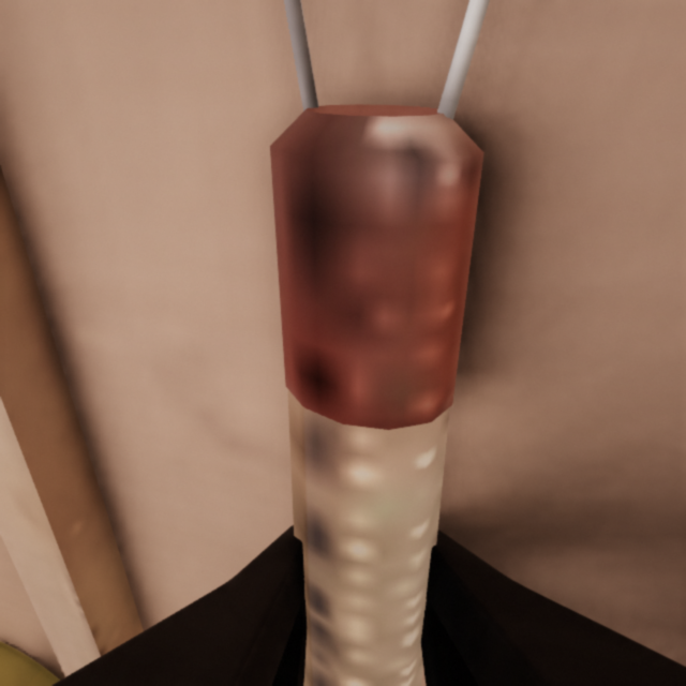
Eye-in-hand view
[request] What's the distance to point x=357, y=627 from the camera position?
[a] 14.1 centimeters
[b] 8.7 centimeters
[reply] b
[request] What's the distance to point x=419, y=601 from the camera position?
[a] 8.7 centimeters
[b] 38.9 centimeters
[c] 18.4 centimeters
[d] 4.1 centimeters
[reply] a
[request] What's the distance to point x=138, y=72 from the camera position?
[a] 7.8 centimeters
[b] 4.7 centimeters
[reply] a
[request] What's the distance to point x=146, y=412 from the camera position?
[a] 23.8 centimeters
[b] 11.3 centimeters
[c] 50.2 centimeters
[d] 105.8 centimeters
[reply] b
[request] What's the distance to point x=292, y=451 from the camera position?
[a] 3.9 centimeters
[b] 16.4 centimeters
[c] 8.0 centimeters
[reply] c
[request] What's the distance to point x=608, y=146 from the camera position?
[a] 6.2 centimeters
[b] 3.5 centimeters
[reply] a
